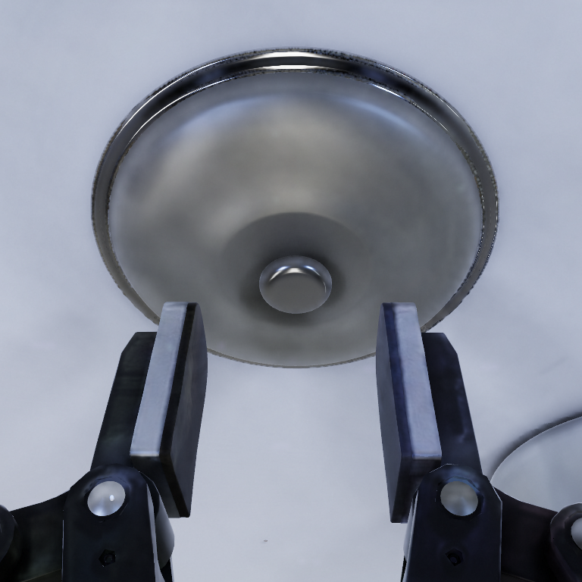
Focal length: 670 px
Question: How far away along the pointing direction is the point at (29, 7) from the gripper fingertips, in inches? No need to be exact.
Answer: About 1 inch.

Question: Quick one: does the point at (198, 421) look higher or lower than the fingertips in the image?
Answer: The point at (198, 421) is lower in the image.

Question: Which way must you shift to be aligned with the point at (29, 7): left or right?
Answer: Left.

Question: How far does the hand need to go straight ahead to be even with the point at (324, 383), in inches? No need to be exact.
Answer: About 1 inch.

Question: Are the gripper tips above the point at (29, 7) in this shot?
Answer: No.

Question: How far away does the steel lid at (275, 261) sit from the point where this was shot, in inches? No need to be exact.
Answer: About 6 inches.

